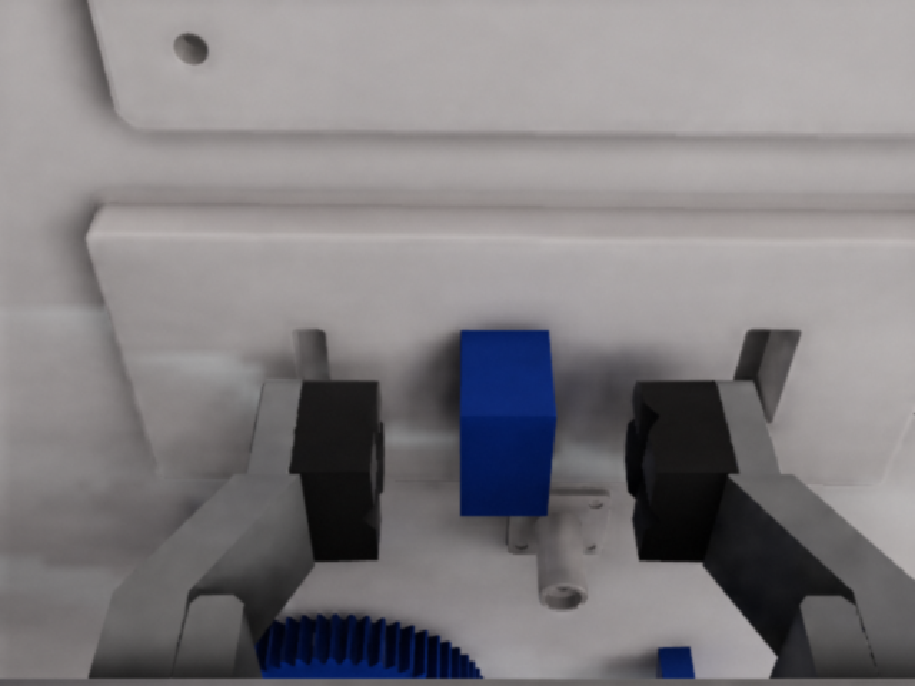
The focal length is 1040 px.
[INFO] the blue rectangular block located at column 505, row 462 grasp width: 1.2 centimeters.
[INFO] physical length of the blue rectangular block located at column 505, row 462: 2.6 centimeters.
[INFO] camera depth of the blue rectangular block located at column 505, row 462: 13.7 centimeters.
